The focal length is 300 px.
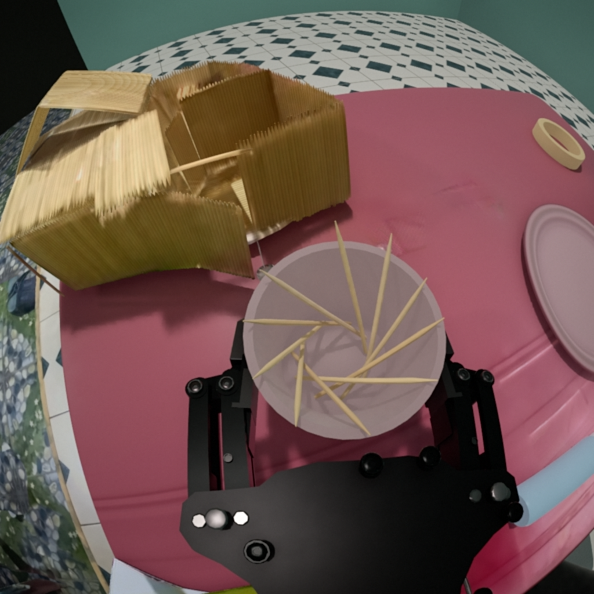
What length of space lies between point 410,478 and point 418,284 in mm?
63

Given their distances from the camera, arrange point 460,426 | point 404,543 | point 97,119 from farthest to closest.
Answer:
point 97,119 → point 460,426 → point 404,543

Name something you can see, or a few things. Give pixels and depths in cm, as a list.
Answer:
- beige tape roll [575,149]: 22.7 cm
- toothpick [312,304]: 10.8 cm
- stick house model [127,145]: 12.0 cm

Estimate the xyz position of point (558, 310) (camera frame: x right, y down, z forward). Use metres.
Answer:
(0.190, 0.009, 0.159)

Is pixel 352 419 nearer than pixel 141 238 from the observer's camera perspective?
Yes

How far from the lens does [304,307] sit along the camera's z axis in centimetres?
13.1

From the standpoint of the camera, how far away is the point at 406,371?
107 millimetres

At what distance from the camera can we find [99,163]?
0.12 m

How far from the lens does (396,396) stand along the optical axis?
0.329ft

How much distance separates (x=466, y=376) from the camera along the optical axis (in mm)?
85

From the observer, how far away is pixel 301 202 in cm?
17.2

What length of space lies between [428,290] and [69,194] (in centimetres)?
16.7

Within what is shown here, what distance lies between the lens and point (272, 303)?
0.349 feet

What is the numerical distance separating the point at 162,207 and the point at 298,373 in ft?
0.30

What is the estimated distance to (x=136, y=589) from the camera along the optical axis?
0.319ft

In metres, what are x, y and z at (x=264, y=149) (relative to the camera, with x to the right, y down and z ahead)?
(-0.016, -0.071, 0.132)

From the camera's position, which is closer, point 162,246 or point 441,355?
point 441,355

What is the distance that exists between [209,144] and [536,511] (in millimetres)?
298
